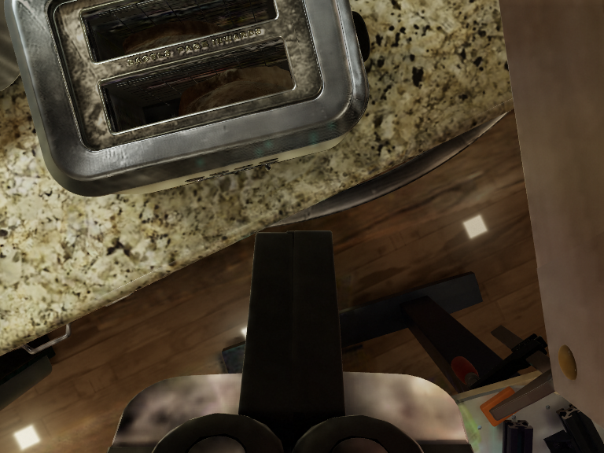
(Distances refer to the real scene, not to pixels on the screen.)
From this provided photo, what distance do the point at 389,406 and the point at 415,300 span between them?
148.2 cm

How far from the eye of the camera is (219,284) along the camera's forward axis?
63.22 inches

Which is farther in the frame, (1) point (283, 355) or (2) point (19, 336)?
(2) point (19, 336)

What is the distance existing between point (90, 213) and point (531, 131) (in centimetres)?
58.5

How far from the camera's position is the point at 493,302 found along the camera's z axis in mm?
1612

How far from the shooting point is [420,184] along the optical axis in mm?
1589

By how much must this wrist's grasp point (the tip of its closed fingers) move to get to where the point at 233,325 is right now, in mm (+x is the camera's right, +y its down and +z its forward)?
(-174, 244, 1516)

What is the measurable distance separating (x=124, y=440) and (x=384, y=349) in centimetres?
160.3

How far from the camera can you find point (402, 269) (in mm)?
1605

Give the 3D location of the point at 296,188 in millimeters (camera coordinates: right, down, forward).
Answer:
(-6, -41, 677)

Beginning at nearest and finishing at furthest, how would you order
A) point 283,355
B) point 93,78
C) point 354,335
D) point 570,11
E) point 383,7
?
point 283,355, point 570,11, point 93,78, point 383,7, point 354,335

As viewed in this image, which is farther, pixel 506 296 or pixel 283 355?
pixel 506 296

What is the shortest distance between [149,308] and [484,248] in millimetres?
872

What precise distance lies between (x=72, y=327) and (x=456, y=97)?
1.27 m

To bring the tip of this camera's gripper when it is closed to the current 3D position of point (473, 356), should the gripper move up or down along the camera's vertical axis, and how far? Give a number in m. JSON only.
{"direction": "down", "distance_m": 0.200}

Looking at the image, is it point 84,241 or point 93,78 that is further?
point 84,241

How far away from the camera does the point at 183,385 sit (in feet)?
0.22

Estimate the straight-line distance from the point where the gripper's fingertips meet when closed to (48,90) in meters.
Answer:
0.43

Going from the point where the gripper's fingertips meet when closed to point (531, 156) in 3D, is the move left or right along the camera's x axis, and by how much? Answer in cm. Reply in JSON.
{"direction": "right", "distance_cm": 6.5}

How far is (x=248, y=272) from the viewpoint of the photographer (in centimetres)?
160.4

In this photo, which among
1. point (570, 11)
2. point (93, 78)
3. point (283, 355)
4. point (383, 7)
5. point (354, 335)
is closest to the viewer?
point (283, 355)

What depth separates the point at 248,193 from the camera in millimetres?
677

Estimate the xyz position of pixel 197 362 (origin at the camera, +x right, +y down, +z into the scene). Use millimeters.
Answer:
(-269, 353, 1621)

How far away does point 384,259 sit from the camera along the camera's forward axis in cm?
160.3

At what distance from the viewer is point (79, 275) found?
0.68 m

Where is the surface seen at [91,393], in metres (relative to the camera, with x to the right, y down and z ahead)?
(-0.545, 0.433, 1.625)

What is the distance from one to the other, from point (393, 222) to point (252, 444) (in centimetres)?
156.1
